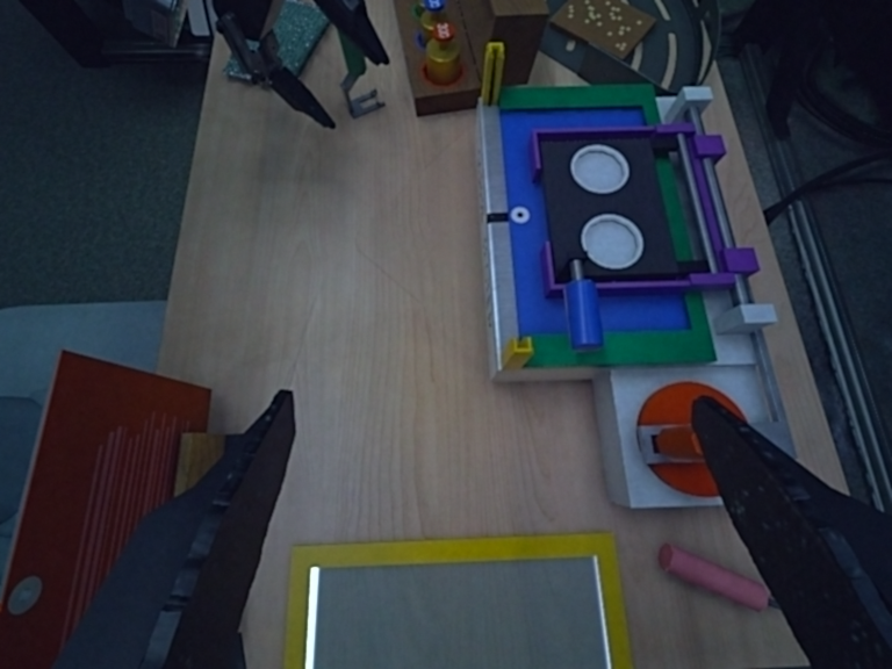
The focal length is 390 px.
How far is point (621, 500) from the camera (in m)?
0.299
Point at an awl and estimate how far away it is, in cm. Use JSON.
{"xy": [746, 589], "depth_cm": 28.9}
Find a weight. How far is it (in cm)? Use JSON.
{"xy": [448, 59], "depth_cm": 39.5}
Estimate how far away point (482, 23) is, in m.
0.442
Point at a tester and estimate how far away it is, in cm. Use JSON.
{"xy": [655, 178], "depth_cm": 32.3}
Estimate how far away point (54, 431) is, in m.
0.203
